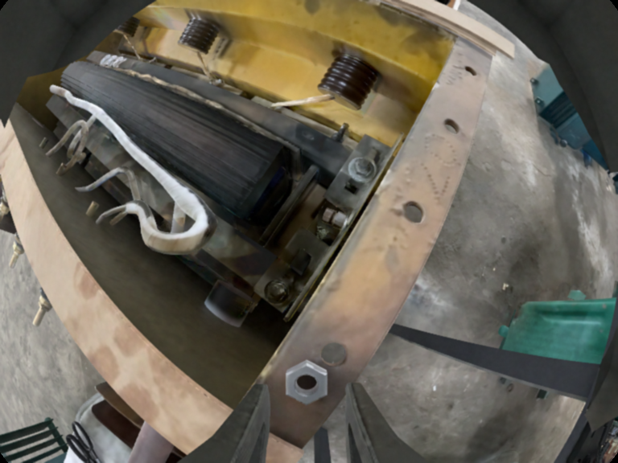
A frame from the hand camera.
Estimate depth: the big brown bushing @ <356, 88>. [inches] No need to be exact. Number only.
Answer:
12
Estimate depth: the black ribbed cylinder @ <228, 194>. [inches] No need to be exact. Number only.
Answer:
11
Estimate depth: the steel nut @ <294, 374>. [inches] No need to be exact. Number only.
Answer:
4
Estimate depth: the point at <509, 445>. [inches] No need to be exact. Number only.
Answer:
32
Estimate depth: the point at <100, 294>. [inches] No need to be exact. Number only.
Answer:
4
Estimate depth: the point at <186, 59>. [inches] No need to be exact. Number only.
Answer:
19
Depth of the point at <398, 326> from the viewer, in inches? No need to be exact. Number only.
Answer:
36
